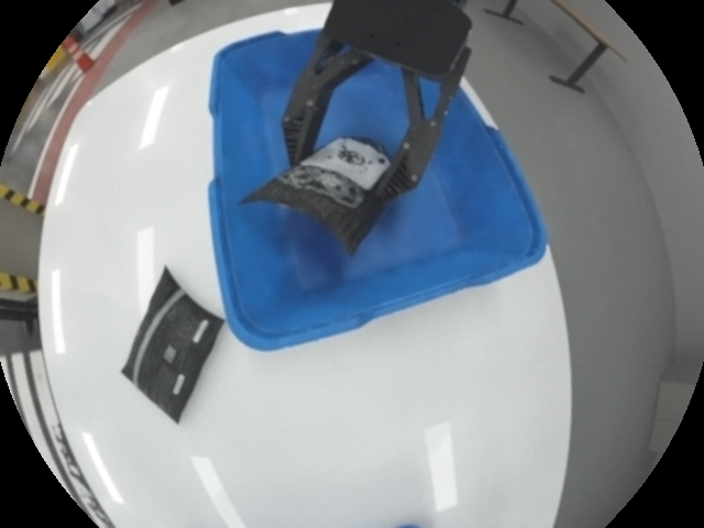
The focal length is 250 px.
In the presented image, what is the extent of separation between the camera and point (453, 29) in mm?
83

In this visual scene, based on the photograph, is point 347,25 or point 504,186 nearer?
point 347,25

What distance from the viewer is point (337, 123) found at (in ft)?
0.813

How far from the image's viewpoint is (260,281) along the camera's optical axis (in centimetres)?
17.2

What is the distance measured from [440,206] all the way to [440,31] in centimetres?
16.7

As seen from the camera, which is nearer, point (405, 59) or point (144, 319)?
point (405, 59)

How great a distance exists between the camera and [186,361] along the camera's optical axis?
7.02 inches

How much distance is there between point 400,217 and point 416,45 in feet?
0.504

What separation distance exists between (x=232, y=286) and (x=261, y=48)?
268 millimetres

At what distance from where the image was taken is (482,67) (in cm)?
127.0

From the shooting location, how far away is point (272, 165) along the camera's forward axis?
23.4cm

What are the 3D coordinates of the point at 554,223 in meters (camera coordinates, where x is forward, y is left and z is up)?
(1.059, -1.118, 0.221)

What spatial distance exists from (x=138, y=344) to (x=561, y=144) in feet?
7.079

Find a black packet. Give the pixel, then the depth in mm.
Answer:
[329,187], 165 mm

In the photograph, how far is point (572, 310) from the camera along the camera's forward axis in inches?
38.50

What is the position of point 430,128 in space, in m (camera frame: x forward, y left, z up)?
(0.137, -0.050, 0.086)

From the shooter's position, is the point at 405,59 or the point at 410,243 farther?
the point at 410,243

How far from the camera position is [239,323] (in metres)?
0.135
